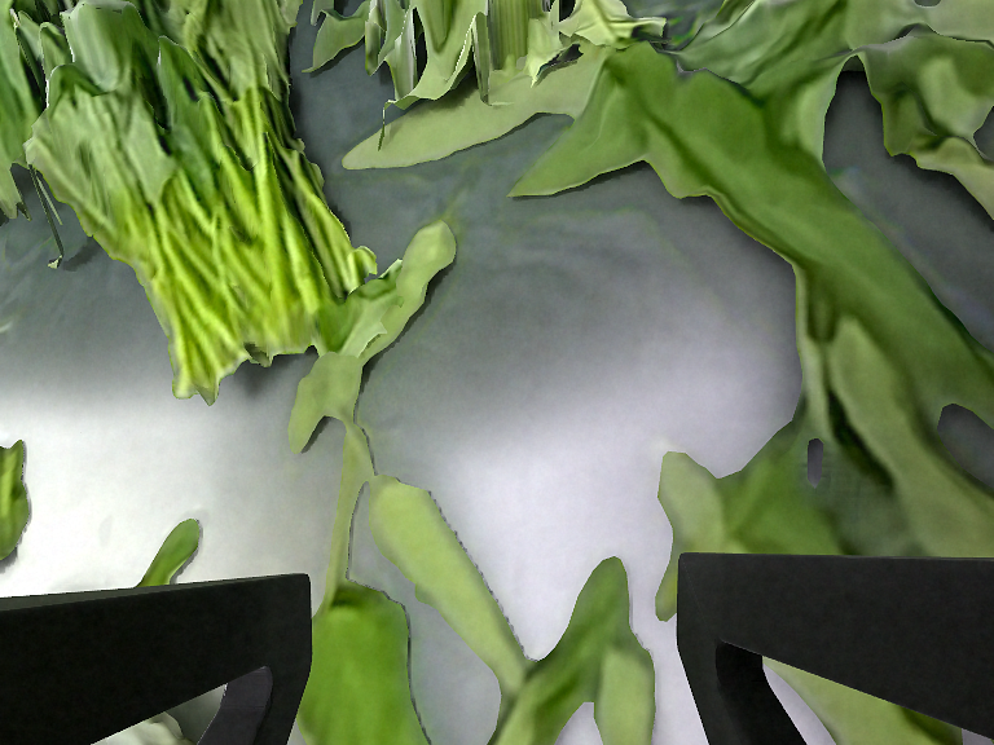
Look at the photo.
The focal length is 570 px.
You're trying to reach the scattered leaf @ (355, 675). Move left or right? left
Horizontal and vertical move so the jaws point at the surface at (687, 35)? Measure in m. 0.089 meters right, 0.176 meters up
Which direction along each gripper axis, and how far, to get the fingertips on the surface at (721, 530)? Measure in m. 0.083 meters right, 0.034 meters down, 0.125 meters forward
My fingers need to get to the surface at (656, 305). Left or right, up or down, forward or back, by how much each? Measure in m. 0.068 meters right, 0.051 meters up, 0.164 meters forward
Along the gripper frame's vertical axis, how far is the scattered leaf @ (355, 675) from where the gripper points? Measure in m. 0.117 meters down
